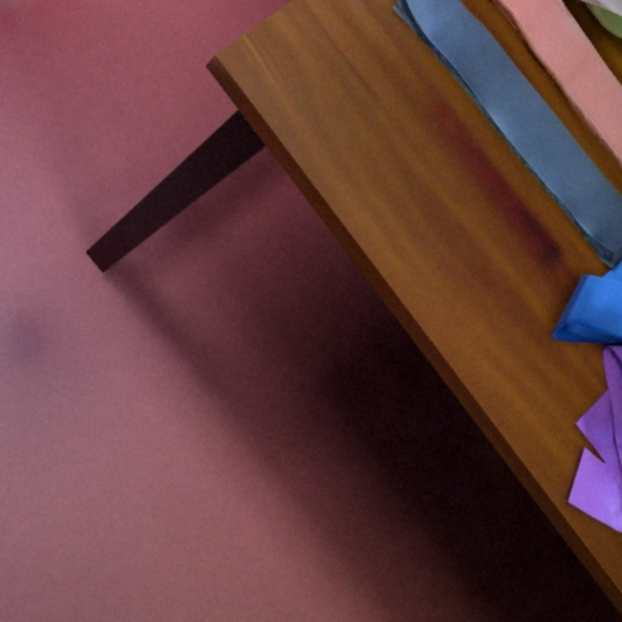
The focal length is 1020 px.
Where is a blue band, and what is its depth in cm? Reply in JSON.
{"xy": [596, 310], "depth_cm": 87.1}
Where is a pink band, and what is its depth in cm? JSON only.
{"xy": [610, 117], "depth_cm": 92.8}
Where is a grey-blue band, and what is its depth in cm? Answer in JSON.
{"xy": [496, 84], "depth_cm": 88.3}
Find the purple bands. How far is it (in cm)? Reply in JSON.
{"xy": [592, 491], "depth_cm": 86.7}
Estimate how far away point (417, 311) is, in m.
0.830
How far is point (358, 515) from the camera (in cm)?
157.6
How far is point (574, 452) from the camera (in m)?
0.870
